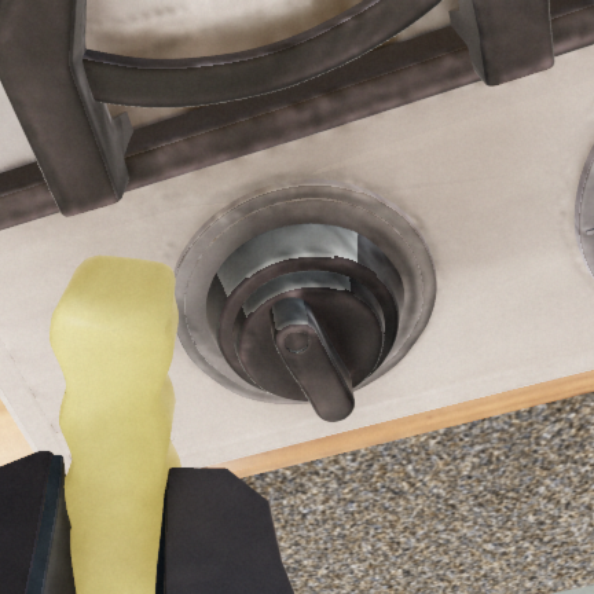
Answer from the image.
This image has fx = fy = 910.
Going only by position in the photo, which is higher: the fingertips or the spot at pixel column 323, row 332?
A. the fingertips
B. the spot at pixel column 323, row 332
B
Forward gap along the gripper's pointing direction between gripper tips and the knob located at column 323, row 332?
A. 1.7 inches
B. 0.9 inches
A
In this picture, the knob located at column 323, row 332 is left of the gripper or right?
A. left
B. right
B
